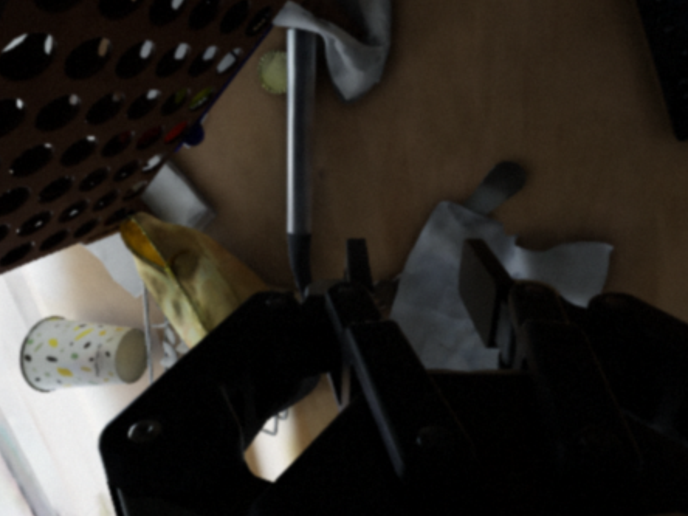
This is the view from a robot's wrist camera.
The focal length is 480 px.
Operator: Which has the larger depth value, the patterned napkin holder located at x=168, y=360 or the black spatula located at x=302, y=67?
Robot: The patterned napkin holder is deeper.
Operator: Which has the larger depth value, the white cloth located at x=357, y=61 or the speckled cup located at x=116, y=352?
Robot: The speckled cup is deeper.
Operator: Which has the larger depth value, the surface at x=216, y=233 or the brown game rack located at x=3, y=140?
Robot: The surface at x=216, y=233 is deeper.
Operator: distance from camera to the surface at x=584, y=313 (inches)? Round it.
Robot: Maybe 5 inches.
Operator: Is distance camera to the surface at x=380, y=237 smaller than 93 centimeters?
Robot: Yes.
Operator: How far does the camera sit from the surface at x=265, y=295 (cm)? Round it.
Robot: About 12 centimeters.
